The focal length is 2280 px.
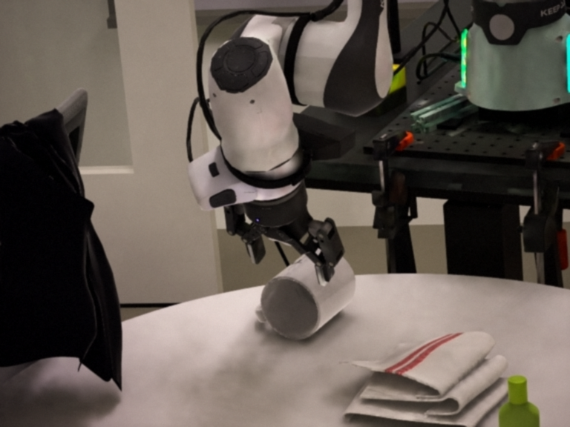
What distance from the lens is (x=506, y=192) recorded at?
9.365 ft

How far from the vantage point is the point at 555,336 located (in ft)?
8.821

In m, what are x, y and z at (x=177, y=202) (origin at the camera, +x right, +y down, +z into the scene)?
(-0.218, -0.023, 4.643)

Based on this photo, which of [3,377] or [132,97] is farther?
[132,97]

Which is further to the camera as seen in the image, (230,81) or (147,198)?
(147,198)

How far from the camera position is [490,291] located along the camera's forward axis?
2.826 meters

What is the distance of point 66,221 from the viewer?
8.207 feet

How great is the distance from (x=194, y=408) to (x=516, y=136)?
630mm

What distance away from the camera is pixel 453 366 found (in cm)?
254.0

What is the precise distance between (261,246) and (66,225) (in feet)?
0.972

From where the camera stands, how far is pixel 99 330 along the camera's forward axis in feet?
8.455

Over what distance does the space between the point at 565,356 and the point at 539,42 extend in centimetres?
48.3

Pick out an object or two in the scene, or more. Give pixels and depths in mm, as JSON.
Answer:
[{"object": "white towel", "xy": [413, 388], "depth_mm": 2532}]

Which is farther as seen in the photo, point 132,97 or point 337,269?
point 132,97

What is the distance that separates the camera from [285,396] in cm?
259.9

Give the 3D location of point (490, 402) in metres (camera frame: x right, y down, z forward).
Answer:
(0.226, 0.209, 2.516)

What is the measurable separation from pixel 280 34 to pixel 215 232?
219.1 cm

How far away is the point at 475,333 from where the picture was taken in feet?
8.574
